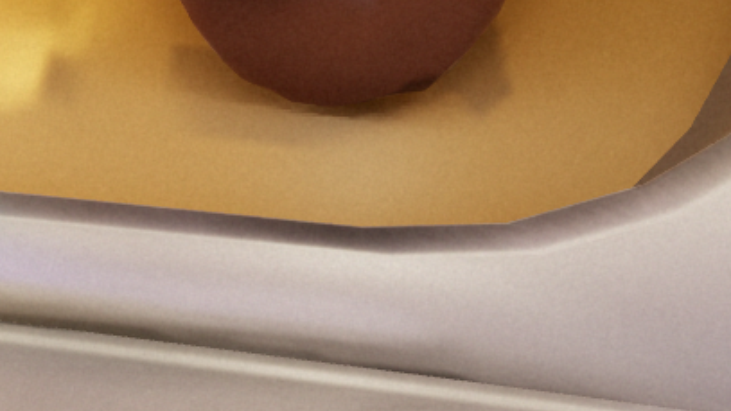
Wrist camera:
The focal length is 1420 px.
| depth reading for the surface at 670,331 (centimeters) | 14 |
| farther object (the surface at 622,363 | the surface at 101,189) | surface at 101,189 |
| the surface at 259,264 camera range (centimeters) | 14 |
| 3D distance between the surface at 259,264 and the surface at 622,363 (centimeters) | 4 |
